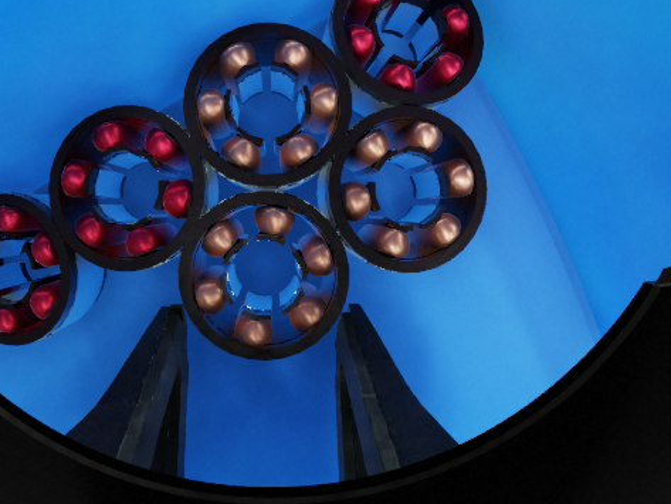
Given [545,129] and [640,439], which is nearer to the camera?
[640,439]

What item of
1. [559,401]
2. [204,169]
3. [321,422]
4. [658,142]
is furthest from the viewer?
[321,422]

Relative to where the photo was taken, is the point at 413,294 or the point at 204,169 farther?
the point at 413,294

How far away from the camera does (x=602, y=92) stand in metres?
0.081

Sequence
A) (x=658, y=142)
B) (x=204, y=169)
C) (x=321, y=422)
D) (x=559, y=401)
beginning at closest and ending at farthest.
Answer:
(x=559, y=401), (x=658, y=142), (x=204, y=169), (x=321, y=422)

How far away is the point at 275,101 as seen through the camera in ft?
0.380

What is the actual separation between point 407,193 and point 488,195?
0.023 meters

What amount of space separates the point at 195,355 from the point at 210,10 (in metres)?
0.084

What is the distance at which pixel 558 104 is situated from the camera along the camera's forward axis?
0.097 meters

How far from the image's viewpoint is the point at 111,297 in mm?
115

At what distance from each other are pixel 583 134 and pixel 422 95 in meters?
0.038

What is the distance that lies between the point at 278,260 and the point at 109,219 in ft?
0.142

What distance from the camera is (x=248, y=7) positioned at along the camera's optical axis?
86 mm

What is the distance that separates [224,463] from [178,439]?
0.093ft

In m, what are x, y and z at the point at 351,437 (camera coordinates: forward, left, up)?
(0.105, -0.004, -0.043)

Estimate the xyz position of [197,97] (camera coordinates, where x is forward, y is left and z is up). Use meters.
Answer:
(0.093, 0.028, 0.032)

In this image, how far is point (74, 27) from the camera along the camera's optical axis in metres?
0.059

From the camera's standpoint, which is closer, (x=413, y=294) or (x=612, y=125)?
(x=612, y=125)

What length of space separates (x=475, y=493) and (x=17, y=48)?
0.075 m

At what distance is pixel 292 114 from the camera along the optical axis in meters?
0.117

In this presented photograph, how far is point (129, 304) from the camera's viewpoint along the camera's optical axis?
0.116 metres

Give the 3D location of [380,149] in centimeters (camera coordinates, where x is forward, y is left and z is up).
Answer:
(9.6, -0.9, 2.1)

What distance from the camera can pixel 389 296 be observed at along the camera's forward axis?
0.124m
